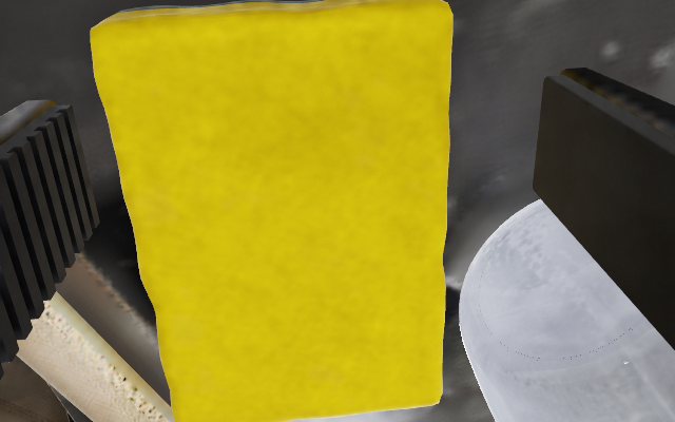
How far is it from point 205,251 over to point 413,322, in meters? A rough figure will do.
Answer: 0.05m
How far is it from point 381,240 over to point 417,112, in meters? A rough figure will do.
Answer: 0.03m
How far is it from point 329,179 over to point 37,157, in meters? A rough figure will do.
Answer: 0.06m
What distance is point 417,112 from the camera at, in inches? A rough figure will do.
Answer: 5in
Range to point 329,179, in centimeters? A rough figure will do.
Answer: 13cm
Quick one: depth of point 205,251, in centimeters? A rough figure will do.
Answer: 14cm
